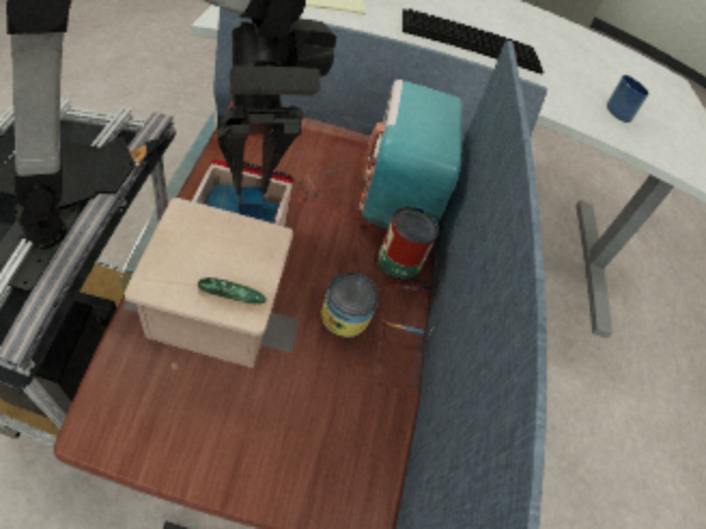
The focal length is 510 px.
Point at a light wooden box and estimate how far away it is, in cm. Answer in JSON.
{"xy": [229, 244], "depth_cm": 57.0}
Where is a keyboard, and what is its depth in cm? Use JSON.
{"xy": [416, 18], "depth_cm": 103.7}
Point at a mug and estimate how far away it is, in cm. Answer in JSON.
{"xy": [618, 104], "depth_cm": 94.5}
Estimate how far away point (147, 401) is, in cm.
57.8
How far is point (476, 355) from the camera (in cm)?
44.8
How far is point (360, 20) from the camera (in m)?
1.030
